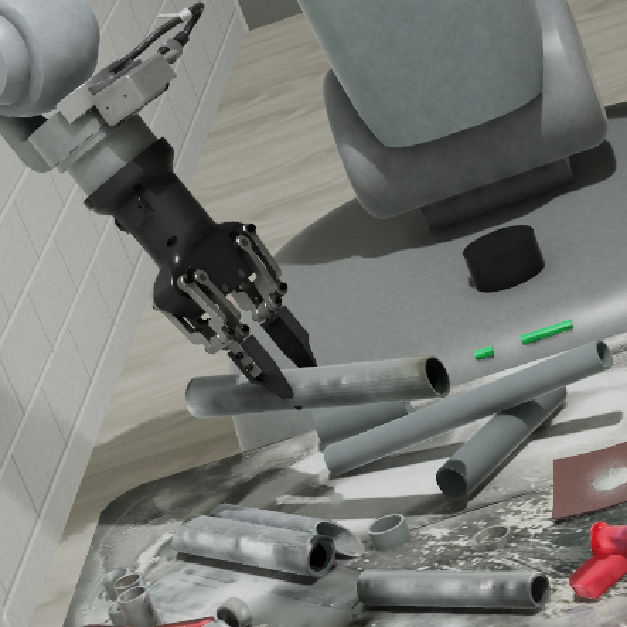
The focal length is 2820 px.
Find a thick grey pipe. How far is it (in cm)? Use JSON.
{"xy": [331, 388], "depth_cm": 188.0}
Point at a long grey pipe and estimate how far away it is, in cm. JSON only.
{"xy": [466, 412], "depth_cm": 195.7}
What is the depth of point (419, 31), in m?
2.238
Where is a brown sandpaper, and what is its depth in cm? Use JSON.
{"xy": [569, 501], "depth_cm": 184.1}
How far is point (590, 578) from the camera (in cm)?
170.3
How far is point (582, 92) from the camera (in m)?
2.326
